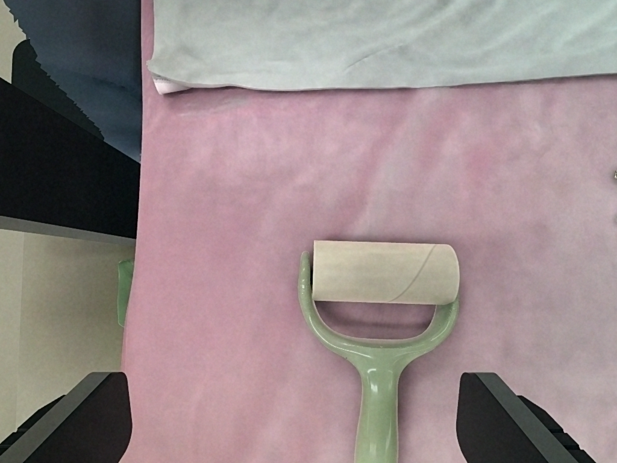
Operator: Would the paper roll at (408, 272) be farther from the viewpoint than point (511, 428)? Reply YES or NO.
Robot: YES
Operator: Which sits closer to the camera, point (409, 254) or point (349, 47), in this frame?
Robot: point (409, 254)
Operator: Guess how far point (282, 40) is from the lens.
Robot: roughly 282 mm
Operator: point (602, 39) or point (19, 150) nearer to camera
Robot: point (602, 39)
